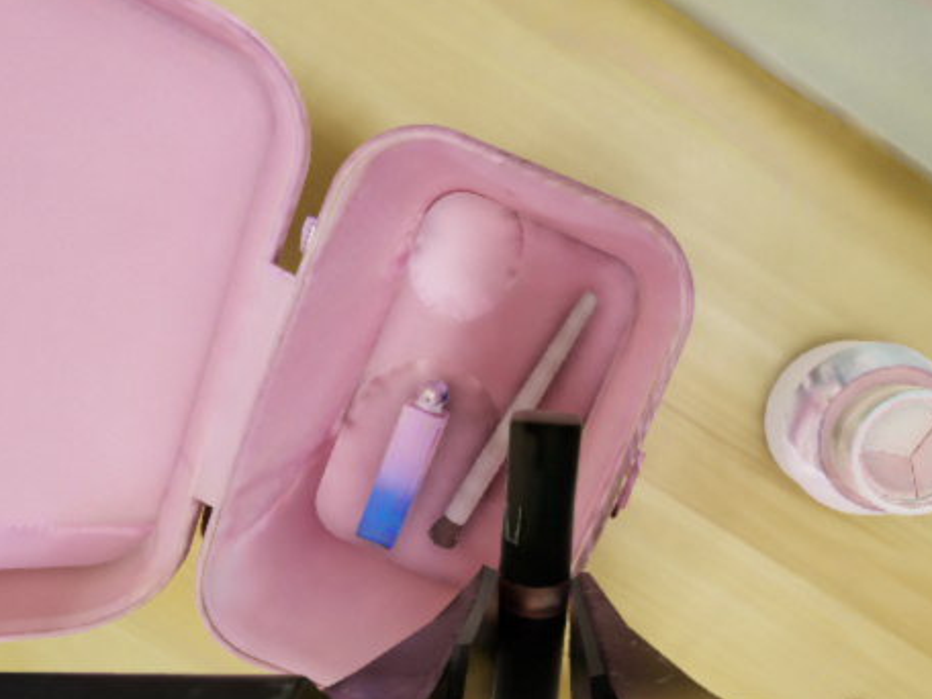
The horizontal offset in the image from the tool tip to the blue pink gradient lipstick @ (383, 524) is 3 inches to the left.
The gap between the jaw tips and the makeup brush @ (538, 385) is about 5 inches.
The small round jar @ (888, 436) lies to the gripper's right.
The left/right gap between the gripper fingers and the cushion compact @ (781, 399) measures 4 inches to the right.
